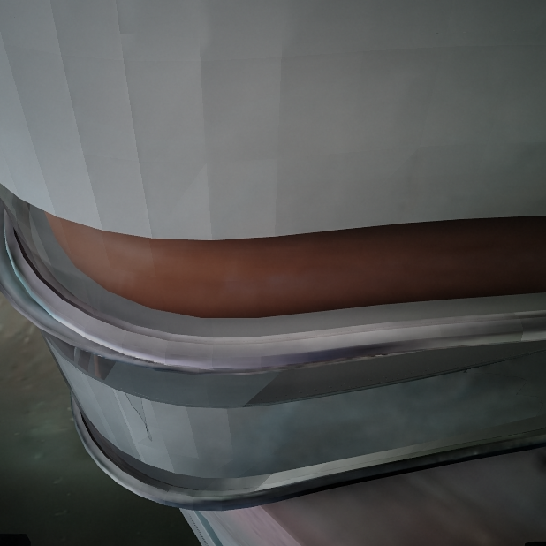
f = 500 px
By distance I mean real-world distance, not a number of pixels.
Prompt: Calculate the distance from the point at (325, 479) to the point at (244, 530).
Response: 4.0 cm

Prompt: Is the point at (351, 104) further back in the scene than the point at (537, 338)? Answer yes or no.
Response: no

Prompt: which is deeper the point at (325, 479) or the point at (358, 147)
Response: the point at (325, 479)

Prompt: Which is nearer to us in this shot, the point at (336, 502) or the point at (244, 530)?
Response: the point at (336, 502)

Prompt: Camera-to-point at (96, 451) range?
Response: 12.5 cm

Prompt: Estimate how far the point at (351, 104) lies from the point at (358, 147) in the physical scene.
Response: 0.5 cm

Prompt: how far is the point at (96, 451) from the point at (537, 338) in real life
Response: 10.3 cm

